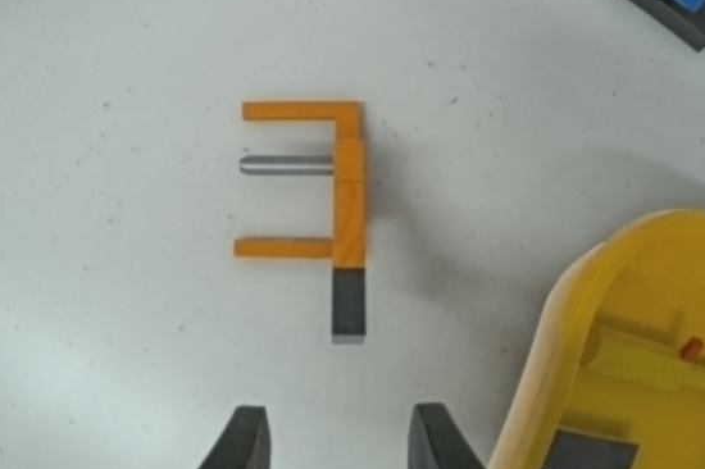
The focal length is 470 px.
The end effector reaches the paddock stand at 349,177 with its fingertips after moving 0.3 cm right, 2.0 cm up and 8.1 cm forward.
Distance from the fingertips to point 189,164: 13.9 cm.
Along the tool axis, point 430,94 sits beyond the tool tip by 14.2 cm.
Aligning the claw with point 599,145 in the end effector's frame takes 12.3 cm right and 1.6 cm up.
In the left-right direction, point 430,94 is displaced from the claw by 4.1 cm right.
